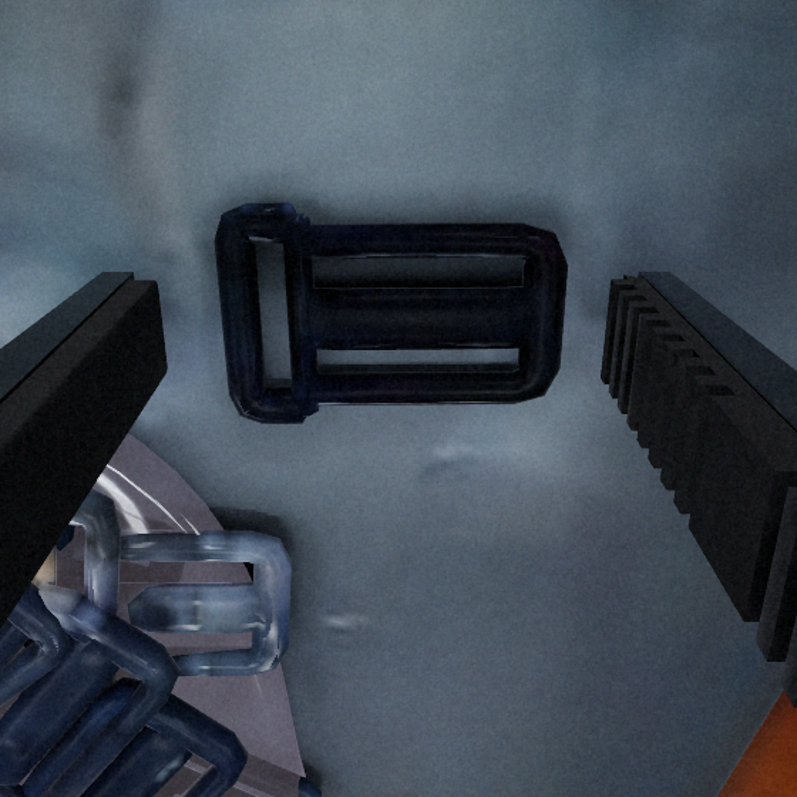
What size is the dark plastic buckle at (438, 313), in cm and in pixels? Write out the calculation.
True size ≈ 4.3 cm
Edge pixels: (220, 313), (565, 313)
Size in pixels = 565 - 220 = 345 px
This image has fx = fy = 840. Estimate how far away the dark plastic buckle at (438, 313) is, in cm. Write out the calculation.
Distance = focal length × true size / size in pixels = 840 × 4.3 / 345 = 10.5 cm
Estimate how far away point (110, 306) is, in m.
0.09
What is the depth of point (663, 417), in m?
0.08
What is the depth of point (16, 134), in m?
0.10
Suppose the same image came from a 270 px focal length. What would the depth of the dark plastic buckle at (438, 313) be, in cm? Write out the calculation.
Distance = focal length × true size / size in pixels = 270 × 4.3 / 345 = 3.4 cm
